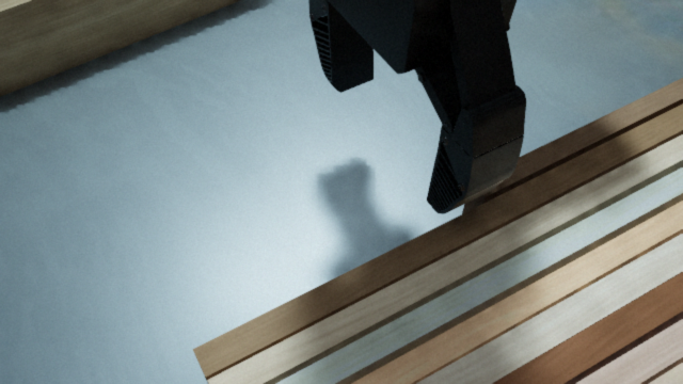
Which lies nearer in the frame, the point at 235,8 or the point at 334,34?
the point at 334,34

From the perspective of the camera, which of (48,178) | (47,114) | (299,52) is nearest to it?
(48,178)

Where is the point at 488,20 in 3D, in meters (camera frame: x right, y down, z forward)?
(0.056, -0.066, 0.253)

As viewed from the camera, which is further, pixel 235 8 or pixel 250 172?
pixel 235 8

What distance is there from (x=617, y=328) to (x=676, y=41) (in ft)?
0.985

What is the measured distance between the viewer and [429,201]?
12.73 inches

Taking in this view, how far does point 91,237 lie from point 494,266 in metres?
0.235

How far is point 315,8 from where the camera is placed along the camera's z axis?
1.168 feet

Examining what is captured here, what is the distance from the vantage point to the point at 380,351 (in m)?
0.285

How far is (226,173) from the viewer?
42.2 centimetres

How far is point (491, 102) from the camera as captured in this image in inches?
10.33

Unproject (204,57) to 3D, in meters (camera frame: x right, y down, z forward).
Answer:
(-0.101, -0.100, 0.486)

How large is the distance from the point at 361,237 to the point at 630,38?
0.273m

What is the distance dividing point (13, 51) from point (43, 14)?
1.31 inches

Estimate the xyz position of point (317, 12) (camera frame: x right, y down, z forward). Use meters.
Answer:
(-0.013, -0.097, 0.356)

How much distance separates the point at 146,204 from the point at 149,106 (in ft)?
0.276

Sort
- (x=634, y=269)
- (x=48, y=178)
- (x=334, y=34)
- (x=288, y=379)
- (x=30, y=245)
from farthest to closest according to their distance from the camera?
(x=48, y=178), (x=30, y=245), (x=334, y=34), (x=634, y=269), (x=288, y=379)

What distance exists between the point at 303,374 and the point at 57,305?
0.167m

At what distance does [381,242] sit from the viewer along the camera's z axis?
39.1 centimetres

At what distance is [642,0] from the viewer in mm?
527

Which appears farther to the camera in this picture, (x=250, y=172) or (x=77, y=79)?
(x=77, y=79)

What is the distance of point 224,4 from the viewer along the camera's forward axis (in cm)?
51.9

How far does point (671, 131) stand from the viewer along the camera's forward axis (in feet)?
1.183
